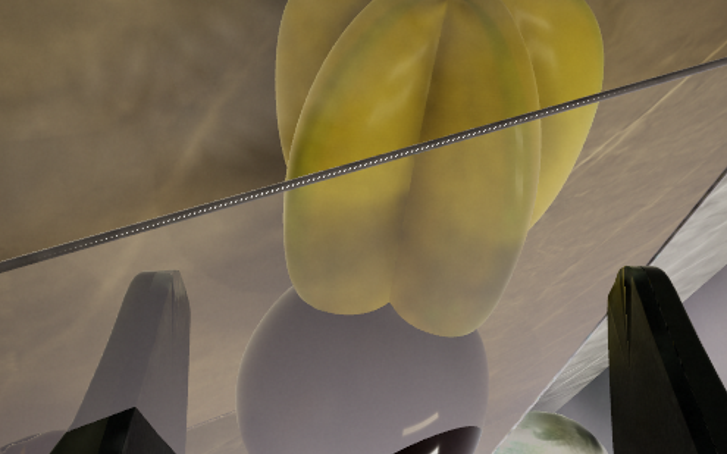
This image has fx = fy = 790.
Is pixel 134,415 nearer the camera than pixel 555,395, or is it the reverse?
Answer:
pixel 134,415
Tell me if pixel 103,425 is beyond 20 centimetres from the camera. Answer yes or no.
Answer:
no
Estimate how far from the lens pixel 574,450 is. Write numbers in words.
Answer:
forty-seven centimetres
